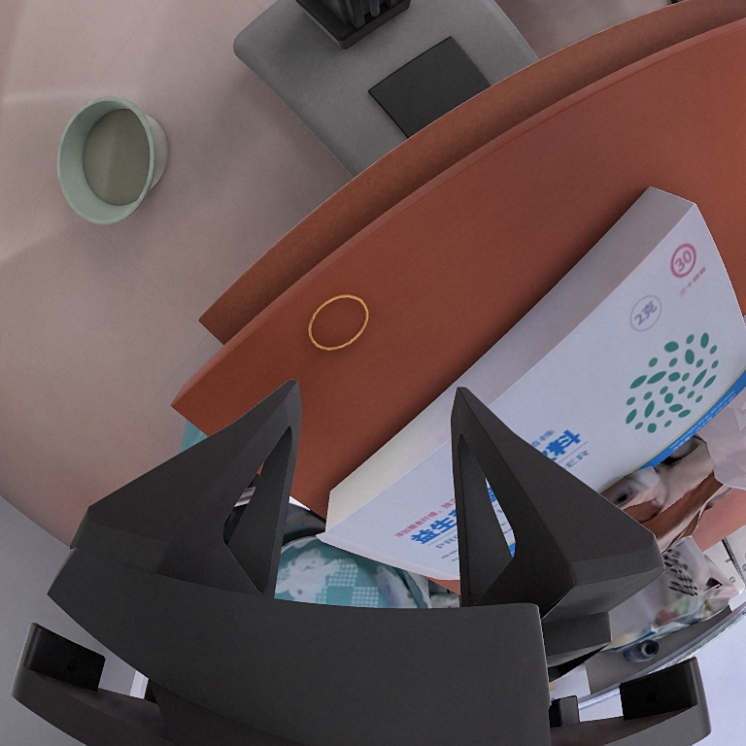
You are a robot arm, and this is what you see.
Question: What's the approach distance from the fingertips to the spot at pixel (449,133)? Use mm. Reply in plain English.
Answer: The spot at pixel (449,133): 131 mm.

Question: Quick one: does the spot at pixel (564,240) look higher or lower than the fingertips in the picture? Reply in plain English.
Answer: In the picture, the spot at pixel (564,240) appears higher than the fingertips.

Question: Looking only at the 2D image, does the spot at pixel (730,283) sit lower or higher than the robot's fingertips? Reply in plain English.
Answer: The spot at pixel (730,283) is higher in the 2D image.

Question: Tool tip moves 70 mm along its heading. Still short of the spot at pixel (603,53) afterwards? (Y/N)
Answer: Y

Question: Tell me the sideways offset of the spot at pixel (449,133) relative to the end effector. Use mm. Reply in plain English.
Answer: Just about 35 mm right.

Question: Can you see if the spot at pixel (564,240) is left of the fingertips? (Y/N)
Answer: N

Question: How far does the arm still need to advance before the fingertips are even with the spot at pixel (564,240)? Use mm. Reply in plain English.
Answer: Roughly 78 mm.

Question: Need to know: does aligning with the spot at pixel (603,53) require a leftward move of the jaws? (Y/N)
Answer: N

